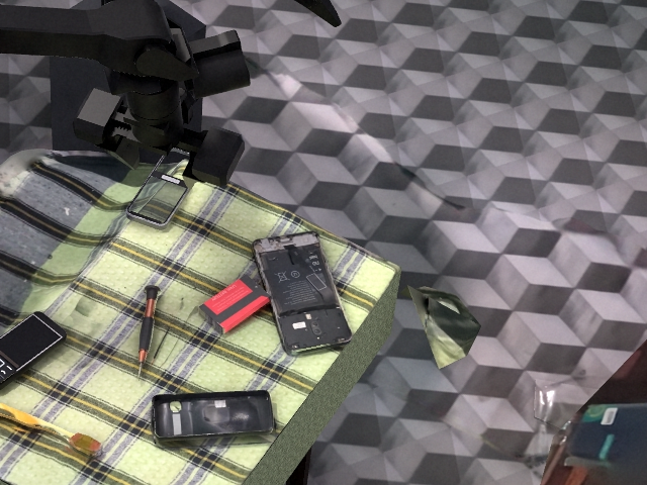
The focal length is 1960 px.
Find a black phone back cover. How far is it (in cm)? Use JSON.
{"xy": [204, 416], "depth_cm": 205.7}
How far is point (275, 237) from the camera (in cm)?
222.7
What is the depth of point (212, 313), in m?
2.14
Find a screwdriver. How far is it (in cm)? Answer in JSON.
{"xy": [149, 291], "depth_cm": 215.7}
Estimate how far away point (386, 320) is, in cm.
225.9
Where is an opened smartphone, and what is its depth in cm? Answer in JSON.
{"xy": [284, 263], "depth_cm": 220.2}
